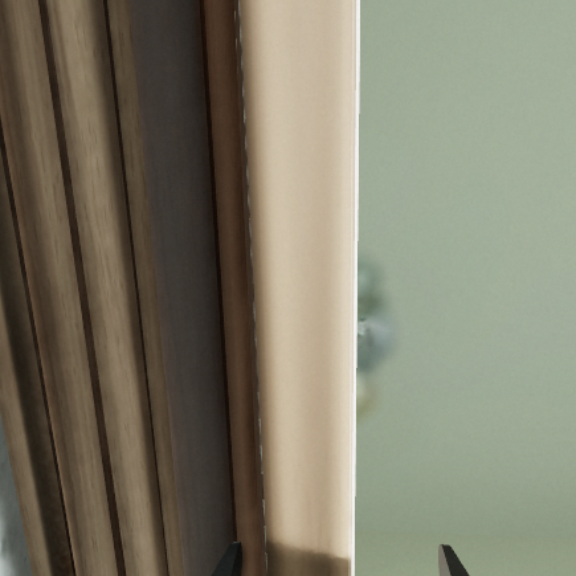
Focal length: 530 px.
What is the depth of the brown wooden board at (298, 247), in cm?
7.4
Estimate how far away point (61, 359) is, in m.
0.147
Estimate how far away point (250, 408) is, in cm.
15.0
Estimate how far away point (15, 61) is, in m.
0.126
